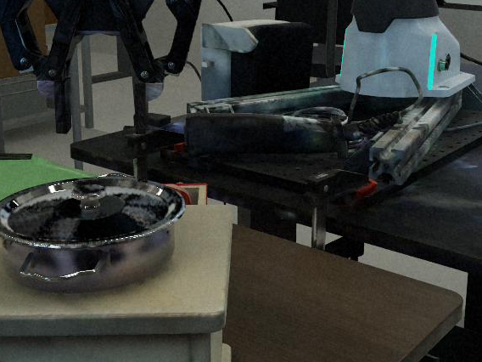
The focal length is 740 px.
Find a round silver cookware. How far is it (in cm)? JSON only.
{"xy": [51, 207], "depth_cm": 38.6}
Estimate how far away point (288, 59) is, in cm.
116.8
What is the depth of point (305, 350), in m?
0.517
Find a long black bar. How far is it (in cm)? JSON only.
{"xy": [261, 138], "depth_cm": 88.5}
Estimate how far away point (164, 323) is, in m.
0.339
